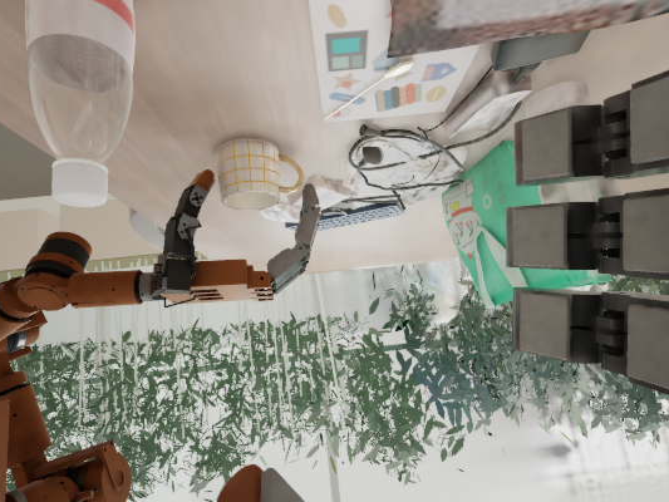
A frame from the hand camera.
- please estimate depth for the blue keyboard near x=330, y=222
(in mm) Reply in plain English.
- The blue keyboard near x=330, y=222 has a depth from the camera of 956mm.
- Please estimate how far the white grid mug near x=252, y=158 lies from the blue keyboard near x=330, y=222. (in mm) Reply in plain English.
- The 3D distance between the white grid mug near x=252, y=158 and the blue keyboard near x=330, y=222 comes to 437mm.
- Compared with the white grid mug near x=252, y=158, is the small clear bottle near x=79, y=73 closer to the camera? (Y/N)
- Y
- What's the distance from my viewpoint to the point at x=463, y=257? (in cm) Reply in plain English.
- Relative to the camera, the point at x=463, y=257 sits at a depth of 80.3cm.
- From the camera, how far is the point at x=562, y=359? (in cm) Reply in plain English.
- From the viewpoint of this photo, the point at x=562, y=359 is 16.9cm away.
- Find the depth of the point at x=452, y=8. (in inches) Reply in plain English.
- Measured from the camera, the point at x=452, y=8 is 13.0in away.
